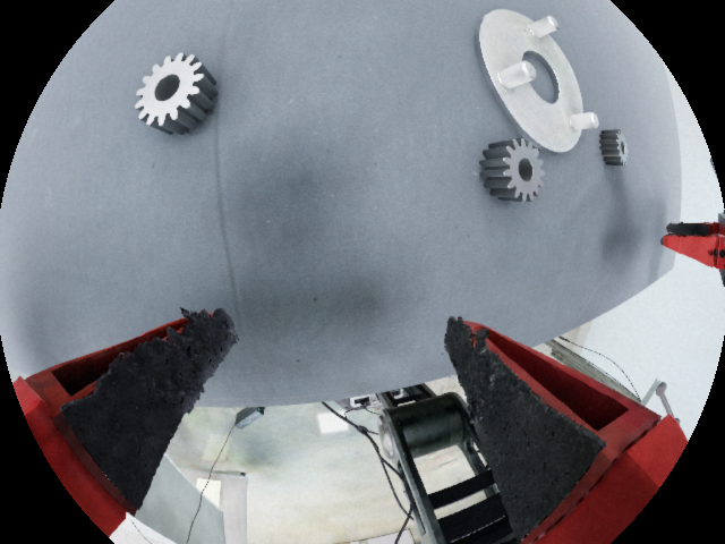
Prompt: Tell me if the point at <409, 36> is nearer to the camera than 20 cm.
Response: yep

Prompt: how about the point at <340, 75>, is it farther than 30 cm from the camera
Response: nope

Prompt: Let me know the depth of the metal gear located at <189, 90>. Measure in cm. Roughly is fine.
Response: 8 cm

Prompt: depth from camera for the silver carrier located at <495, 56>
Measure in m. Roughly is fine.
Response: 0.12 m

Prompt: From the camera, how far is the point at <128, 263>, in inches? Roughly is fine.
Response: 4 in

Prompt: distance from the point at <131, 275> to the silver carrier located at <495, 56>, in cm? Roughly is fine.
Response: 29 cm

